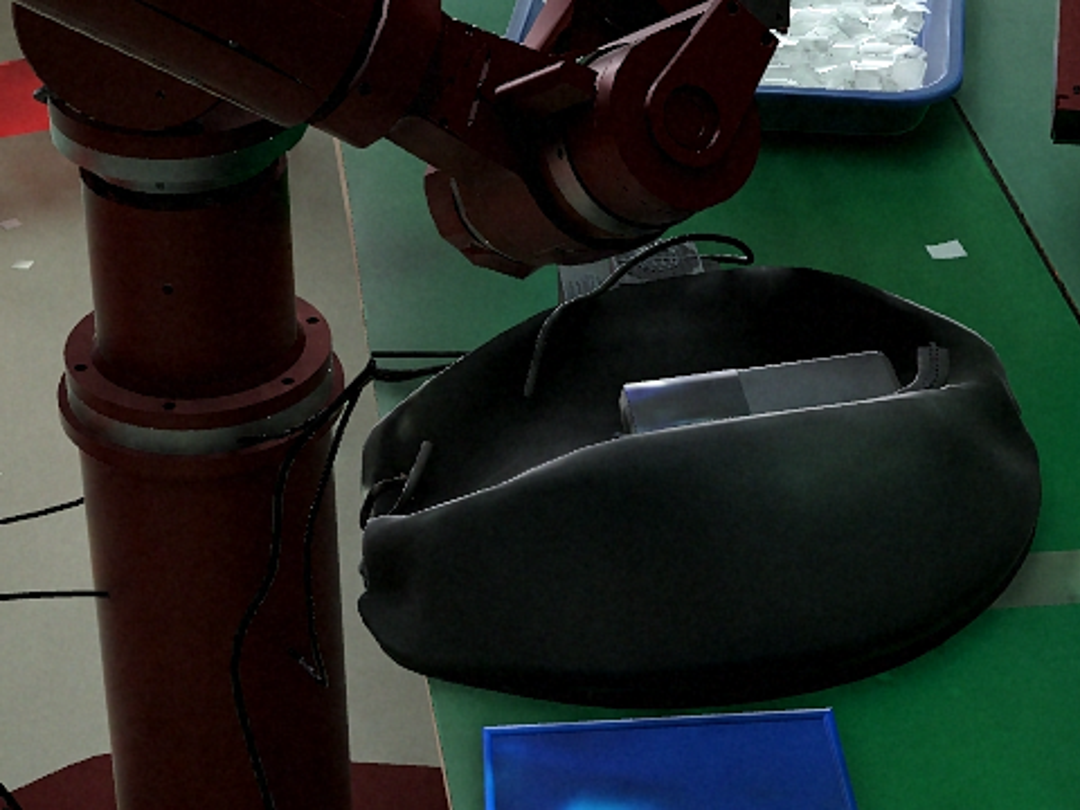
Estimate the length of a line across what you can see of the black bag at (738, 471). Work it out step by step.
True span ≈ 29.8 cm
Endpoints: (362, 471), (1038, 471)
Span in pixels = 1038 − 362 = 676 px
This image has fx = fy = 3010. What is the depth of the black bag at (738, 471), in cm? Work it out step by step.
Depth = focal length × true span / span in pixels = 3010 × 29.8 / 676 = 132.7 cm
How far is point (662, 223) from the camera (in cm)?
110.0
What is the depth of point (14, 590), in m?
2.58
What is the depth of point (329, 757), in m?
1.64
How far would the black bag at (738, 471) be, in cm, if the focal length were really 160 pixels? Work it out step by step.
Depth = focal length × true span / span in pixels = 160 × 29.8 / 676 = 7.1 cm
